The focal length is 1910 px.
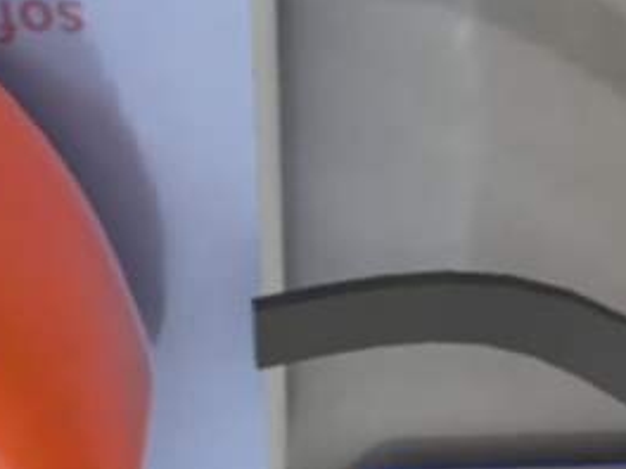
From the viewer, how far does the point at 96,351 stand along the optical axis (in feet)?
0.629

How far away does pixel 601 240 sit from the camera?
247 mm

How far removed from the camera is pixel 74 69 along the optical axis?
0.191 meters

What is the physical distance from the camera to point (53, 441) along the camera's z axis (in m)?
0.179

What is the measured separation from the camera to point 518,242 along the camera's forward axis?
0.248 metres

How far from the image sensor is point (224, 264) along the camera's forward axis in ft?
0.685

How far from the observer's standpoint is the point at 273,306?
0.654 feet

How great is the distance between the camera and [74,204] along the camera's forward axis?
0.194 m

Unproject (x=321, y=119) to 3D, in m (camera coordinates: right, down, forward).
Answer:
(0.001, -0.014, 0.235)

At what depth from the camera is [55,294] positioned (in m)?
0.185
